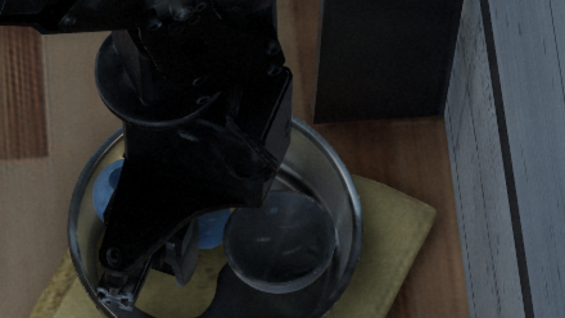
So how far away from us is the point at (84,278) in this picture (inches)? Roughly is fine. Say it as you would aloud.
Thirty-nine inches
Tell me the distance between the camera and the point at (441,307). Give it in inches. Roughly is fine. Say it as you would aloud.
Forty-one inches
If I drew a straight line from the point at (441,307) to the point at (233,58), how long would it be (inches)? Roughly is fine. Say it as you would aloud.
Seven inches
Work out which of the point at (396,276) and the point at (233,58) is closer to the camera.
The point at (233,58)
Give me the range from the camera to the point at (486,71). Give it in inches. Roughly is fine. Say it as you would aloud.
Thirty-eight inches
